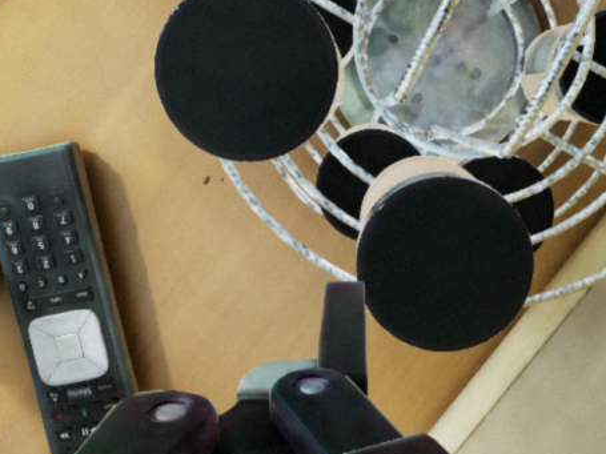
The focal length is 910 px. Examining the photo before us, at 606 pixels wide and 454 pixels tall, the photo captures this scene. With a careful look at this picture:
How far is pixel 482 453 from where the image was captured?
40.2 cm

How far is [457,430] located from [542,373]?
0.198 feet

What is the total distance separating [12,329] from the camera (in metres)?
0.482

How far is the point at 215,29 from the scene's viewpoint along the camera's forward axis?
0.723 ft

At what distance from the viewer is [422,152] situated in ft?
1.445

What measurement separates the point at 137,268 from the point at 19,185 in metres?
0.071

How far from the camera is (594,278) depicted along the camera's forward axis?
0.285 metres

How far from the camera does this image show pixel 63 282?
0.448 metres

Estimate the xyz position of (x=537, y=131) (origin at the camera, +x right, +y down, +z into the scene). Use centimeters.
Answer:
(7.2, -2.9, 27.6)

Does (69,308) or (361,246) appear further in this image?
(69,308)

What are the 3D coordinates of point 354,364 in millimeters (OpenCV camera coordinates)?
(8, 20, 134)

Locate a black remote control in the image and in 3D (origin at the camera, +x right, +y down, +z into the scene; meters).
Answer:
[69,284], at (-0.112, 0.027, 0.450)

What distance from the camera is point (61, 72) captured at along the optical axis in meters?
0.461

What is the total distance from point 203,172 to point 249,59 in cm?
24.6

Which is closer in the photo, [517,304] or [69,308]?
[517,304]

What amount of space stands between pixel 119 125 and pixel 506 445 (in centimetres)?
24.1

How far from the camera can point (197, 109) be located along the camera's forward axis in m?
0.223

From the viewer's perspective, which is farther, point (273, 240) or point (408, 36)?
point (273, 240)
